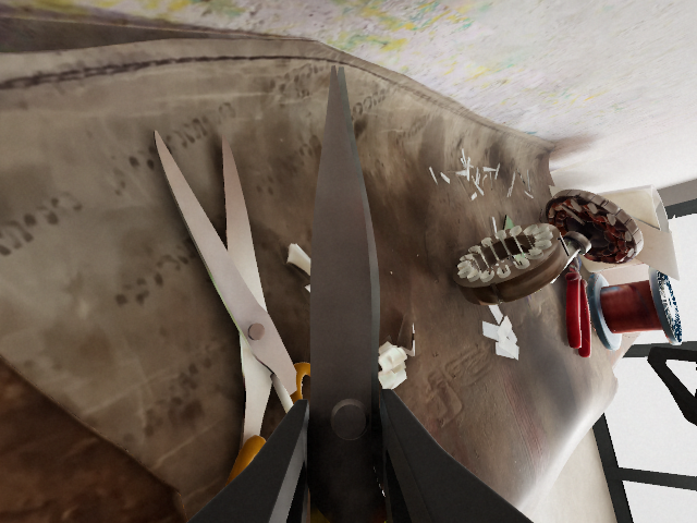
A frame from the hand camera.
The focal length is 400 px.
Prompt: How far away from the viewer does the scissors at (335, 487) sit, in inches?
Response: About 4.0 inches.

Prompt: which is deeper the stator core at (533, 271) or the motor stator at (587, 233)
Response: The motor stator.

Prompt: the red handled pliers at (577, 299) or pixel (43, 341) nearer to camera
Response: Pixel (43, 341).

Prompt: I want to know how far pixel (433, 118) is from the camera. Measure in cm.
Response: About 38.8 centimeters.

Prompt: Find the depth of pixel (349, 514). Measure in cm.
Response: About 10.0 centimeters.

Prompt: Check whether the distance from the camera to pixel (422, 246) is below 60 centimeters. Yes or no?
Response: Yes.

